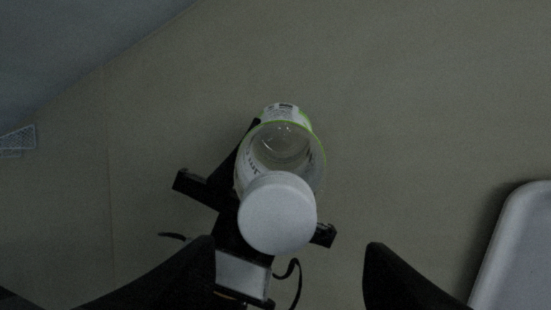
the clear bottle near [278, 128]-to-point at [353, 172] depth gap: 16.3 centimetres.
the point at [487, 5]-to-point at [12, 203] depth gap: 97.0 centimetres.
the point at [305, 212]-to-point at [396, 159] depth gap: 19.0 centimetres.
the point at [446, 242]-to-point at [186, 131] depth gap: 25.1 centimetres.
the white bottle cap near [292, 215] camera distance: 14.1 centimetres.
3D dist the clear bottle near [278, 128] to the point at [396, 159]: 19.0 centimetres.
